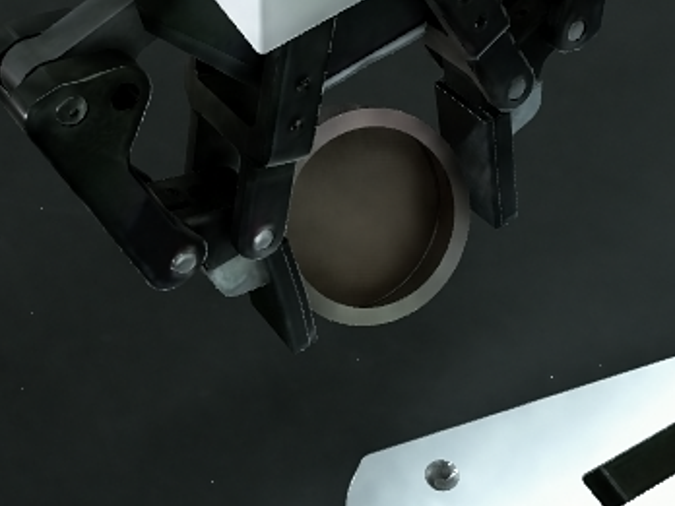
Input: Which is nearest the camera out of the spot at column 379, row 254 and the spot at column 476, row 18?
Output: spot at column 476, row 18
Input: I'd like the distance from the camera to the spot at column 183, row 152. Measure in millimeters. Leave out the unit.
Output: 412
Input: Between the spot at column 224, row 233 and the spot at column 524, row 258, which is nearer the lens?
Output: spot at column 224, row 233
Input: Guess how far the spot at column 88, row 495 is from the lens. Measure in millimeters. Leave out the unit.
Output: 330
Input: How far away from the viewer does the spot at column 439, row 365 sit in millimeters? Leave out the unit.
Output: 356
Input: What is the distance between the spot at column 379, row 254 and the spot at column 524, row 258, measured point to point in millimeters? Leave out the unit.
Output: 83
